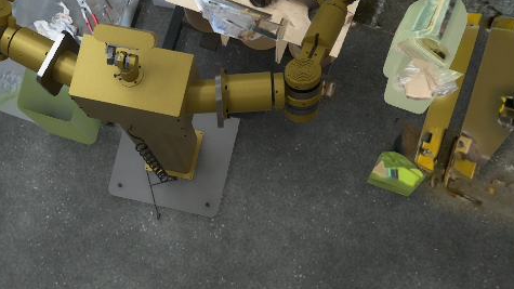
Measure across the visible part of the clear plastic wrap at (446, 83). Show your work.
Physical size: about 12.1 cm
Opposite edges: (426, 76), (458, 87)
Size in the image = sqrt((458 - 426)^2 + (87 - 76)^2) = 34 px
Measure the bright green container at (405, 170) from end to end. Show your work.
Physical size: about 16.9 cm
Opposite edges: (375, 164), (418, 183)
Size in the image = sqrt((418 - 375)^2 + (183 - 164)^2) = 47 px
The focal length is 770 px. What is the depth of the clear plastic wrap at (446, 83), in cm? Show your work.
Distance = focal length * physical size / size in the image = 770 * 12.1 / 34 = 274.0 cm
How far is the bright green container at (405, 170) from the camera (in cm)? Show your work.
Distance = focal length * physical size / size in the image = 770 * 16.9 / 47 = 276.9 cm
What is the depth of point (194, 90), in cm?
206.0
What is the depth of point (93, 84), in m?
2.049
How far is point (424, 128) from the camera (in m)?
2.872
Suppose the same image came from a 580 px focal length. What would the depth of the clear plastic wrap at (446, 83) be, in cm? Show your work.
Distance = focal length * physical size / size in the image = 580 * 12.1 / 34 = 206.4 cm
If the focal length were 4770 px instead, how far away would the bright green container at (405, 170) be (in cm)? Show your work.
Distance = focal length * physical size / size in the image = 4770 * 16.9 / 47 = 1715.2 cm
